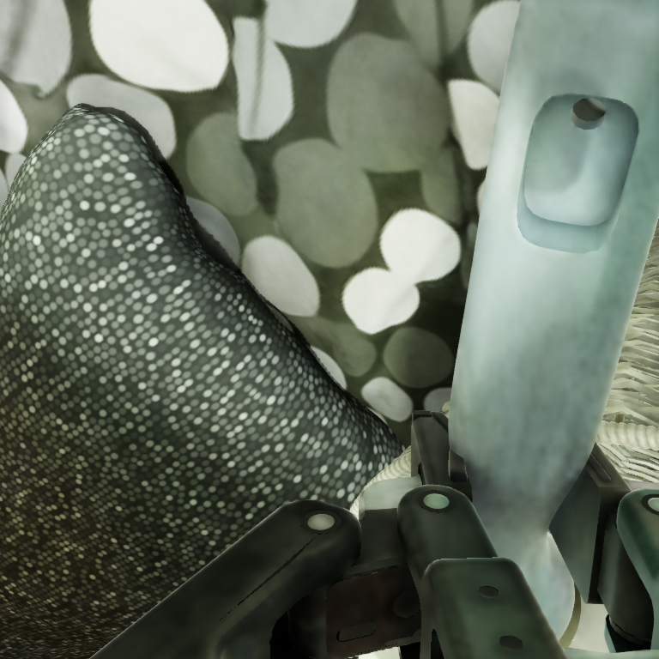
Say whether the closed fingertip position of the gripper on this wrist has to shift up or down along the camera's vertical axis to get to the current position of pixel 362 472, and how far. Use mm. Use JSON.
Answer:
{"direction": "down", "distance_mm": 81}

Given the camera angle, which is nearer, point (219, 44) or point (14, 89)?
point (219, 44)

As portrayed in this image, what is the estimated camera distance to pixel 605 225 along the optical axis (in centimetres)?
10.5

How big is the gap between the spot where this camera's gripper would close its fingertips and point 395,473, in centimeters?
14.1

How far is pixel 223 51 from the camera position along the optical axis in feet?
1.61

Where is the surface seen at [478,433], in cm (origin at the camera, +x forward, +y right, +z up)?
(13.2, 2.5, -1.8)

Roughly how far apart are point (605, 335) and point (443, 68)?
0.37 meters

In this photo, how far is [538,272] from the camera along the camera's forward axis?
10.7 cm

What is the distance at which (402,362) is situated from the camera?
0.58 meters

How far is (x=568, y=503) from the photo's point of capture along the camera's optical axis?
14.6 cm

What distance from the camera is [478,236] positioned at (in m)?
0.11

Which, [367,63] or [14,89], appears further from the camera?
[14,89]

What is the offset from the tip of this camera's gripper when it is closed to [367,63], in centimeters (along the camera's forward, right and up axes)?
(29.7, -1.2, 18.6)

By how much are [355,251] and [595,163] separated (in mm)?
427

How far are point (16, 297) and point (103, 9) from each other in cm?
19.8

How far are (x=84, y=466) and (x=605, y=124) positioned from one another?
0.53m

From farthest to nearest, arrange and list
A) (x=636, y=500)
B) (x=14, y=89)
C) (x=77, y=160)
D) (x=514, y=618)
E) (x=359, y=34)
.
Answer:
(x=14, y=89)
(x=77, y=160)
(x=359, y=34)
(x=636, y=500)
(x=514, y=618)

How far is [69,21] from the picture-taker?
495 millimetres

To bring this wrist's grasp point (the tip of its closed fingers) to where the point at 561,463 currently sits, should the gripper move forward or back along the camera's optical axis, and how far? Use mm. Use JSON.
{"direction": "back", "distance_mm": 36}

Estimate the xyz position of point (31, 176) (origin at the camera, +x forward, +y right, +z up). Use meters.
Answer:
(0.514, -0.198, 0.102)

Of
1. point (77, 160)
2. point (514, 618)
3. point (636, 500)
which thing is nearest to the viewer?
point (514, 618)

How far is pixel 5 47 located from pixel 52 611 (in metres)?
0.47

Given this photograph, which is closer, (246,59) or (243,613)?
(243,613)

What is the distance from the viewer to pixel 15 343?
54.5 centimetres

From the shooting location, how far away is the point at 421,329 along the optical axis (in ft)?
1.84

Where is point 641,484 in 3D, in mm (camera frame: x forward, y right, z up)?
(138, 56, -28)

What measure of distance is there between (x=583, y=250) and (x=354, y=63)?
1.304 ft
